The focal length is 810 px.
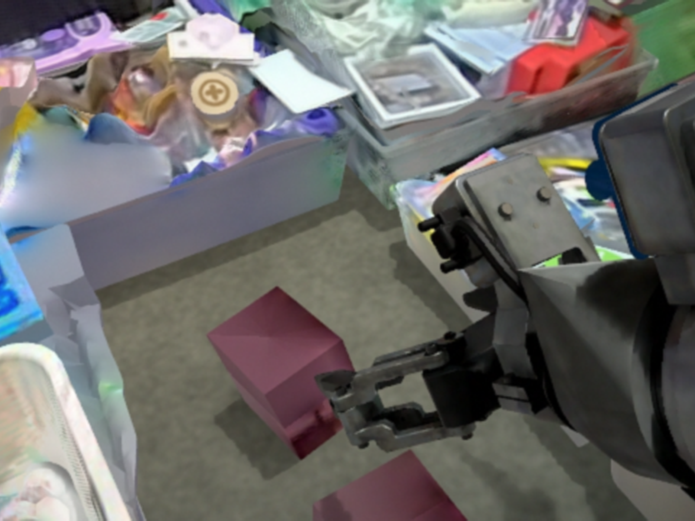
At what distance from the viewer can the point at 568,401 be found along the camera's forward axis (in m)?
0.278

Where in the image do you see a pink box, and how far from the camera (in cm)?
(281, 391), 48.5 cm

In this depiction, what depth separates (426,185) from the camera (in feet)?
2.020

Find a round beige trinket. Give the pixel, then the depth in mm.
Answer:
[217, 91], 698 mm

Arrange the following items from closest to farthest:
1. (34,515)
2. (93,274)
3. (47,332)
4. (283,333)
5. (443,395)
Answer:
1. (443,395)
2. (34,515)
3. (47,332)
4. (283,333)
5. (93,274)

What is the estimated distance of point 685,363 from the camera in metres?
0.231

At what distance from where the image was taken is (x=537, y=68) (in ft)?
2.337

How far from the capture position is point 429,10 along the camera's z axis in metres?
0.754

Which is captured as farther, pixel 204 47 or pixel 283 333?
pixel 204 47

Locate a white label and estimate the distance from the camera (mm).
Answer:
(280, 73), 716 mm

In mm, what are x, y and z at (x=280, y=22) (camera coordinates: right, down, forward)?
(-61, -216, 733)

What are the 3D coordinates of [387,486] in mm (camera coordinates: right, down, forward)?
(22, 126, 451)

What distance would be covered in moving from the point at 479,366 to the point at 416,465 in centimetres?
15.5

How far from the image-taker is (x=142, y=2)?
33.18 inches

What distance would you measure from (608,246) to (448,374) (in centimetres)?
28.6

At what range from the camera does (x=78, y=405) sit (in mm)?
323

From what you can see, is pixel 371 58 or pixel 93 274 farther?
pixel 371 58

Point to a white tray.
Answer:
(31, 411)

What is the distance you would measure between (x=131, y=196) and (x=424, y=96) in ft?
0.852

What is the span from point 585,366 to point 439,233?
0.076m

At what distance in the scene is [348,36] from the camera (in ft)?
2.371
